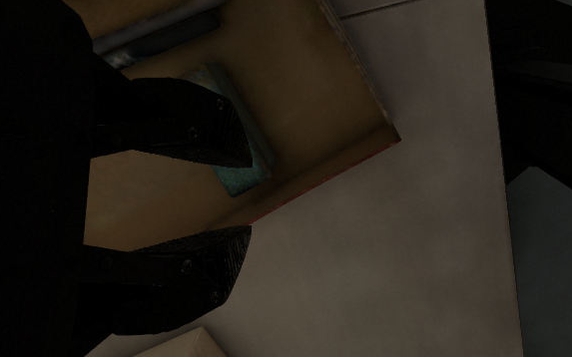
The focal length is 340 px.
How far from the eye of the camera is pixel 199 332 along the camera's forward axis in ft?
1.36

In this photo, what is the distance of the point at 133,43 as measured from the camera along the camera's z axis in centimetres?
30.3

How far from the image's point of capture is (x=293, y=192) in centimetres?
27.5

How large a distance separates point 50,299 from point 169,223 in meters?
0.30

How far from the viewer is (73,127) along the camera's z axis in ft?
0.25

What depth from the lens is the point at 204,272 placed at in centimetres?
14.6

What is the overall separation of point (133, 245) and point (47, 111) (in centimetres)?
33.8

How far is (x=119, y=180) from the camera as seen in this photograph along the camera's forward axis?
358 millimetres

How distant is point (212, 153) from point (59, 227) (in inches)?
3.31

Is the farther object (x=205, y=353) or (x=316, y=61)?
(x=205, y=353)

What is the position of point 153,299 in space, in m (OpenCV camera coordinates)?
(-0.038, 0.036, 0.120)

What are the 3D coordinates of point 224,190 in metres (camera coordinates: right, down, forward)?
(-0.052, 0.008, 0.348)

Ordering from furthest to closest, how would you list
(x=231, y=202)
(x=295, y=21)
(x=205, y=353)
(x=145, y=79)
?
(x=205, y=353), (x=231, y=202), (x=295, y=21), (x=145, y=79)

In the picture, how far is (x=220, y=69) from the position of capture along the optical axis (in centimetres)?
29.1

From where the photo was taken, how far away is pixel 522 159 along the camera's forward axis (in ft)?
2.28

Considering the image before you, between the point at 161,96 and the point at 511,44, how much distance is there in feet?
2.48

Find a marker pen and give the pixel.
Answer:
(115, 58)

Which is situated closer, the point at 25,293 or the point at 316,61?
the point at 25,293
